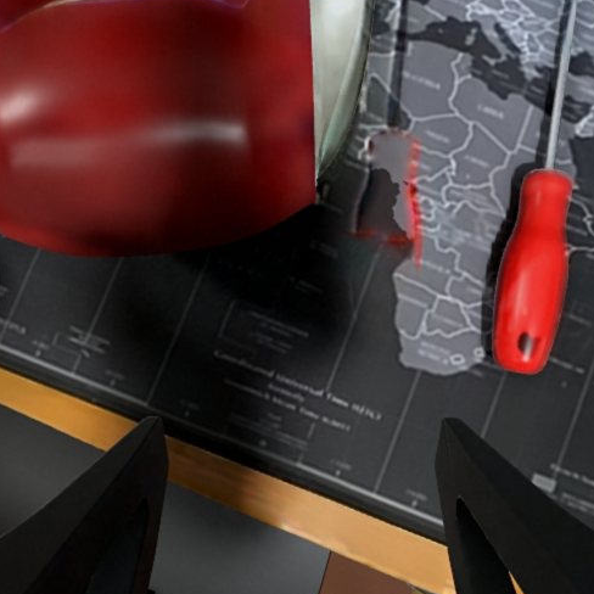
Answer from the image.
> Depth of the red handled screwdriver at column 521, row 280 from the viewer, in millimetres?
around 235 millimetres
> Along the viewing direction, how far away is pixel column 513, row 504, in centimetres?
around 7.4 centimetres
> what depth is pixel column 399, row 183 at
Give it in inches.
around 10.3 inches
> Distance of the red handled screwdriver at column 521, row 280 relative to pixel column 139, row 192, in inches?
around 6.5 inches
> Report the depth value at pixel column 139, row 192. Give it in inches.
around 6.8 inches
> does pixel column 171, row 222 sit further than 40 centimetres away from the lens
no
